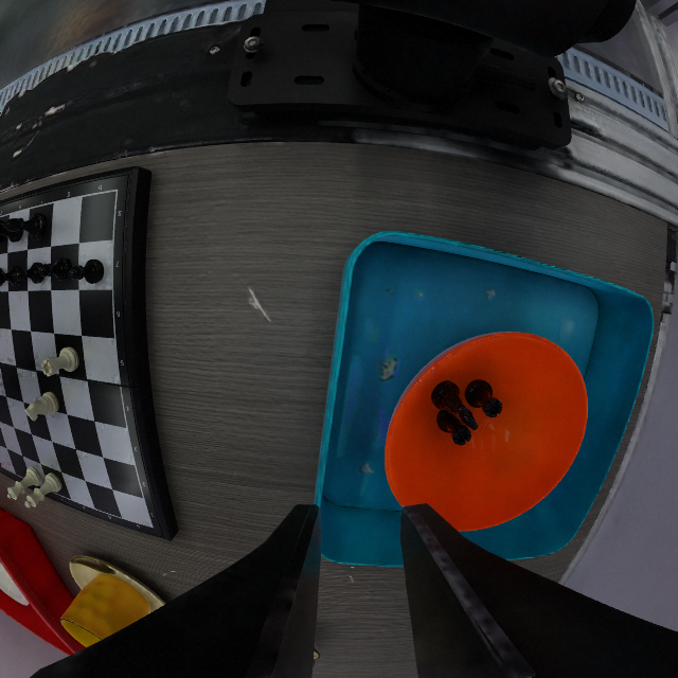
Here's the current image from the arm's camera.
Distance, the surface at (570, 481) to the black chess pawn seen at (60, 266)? 38.6 cm
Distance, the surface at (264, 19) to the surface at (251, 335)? 19.8 cm
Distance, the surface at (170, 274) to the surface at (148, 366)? 6.5 cm
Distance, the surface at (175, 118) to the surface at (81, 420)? 22.7 cm
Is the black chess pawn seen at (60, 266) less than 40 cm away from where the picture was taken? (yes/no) Yes
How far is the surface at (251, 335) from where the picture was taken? 20.1 cm
